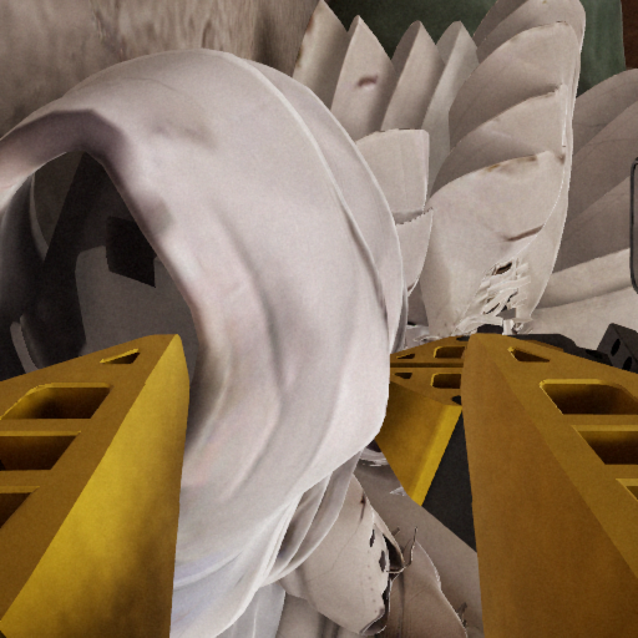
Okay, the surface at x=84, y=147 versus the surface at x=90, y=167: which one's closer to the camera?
The surface at x=84, y=147.
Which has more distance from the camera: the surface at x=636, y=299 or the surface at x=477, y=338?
The surface at x=636, y=299.
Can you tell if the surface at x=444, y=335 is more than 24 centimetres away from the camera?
Yes.
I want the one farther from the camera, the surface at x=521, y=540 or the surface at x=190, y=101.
The surface at x=190, y=101.
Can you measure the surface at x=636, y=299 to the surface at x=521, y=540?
Around 44.6 centimetres.
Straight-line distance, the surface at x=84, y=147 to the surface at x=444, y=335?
Around 41.3 centimetres.
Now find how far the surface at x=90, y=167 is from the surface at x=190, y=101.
Around 8.3 centimetres.
